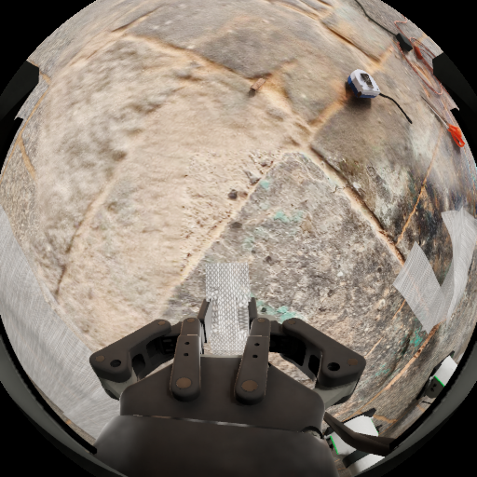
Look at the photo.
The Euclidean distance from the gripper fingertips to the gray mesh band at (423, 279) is 0.411 metres.
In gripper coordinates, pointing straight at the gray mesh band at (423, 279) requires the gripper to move down.
